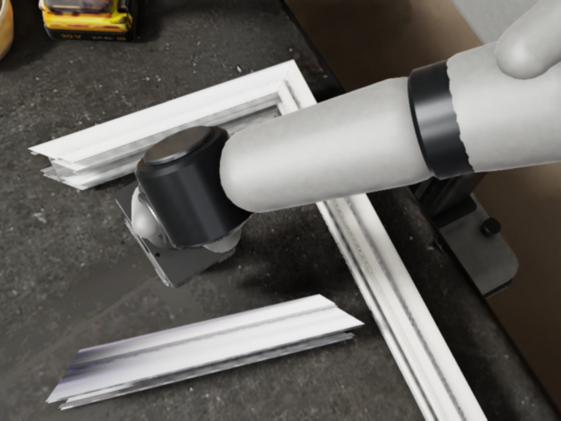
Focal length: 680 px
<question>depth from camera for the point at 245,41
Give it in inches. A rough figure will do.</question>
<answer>34</answer>
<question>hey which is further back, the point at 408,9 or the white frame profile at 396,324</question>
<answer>point at 408,9</answer>
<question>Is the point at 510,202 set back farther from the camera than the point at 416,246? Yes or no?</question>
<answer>yes</answer>
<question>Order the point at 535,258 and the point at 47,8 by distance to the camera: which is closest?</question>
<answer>point at 47,8</answer>
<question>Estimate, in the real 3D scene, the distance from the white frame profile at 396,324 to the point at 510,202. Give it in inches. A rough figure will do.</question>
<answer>49</answer>
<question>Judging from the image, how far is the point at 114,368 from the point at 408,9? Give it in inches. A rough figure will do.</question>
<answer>66</answer>
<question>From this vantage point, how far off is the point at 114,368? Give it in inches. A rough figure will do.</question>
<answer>25</answer>
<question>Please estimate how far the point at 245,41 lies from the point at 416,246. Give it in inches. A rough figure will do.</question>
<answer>13</answer>
